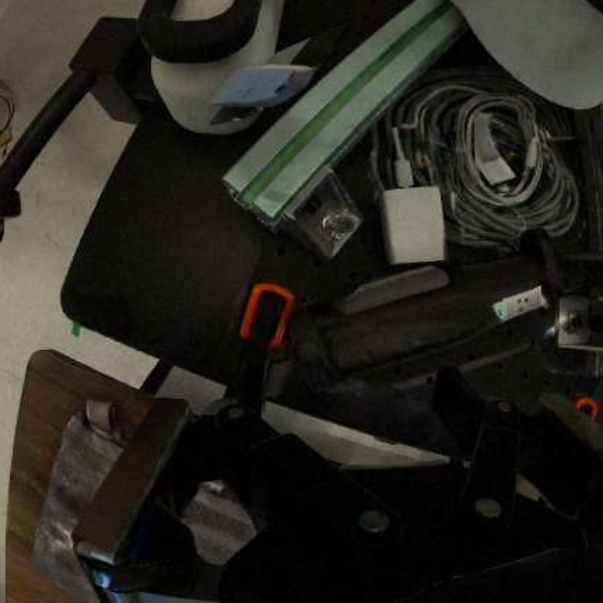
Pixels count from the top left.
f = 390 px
Up or down in my own frame, to aim at the white charger? Return JSON. -> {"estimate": "up"}
how should u move the fingers to reach the point at 119,46 (side, height, depth)
I need it in centimeters. Return JSON. Use signs: + is right and up and forward. -> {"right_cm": -14.8, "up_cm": 19.9, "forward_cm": 11.3}
Should the jaws be shifted right to match up with the white charger? Return JSON. -> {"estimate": true}
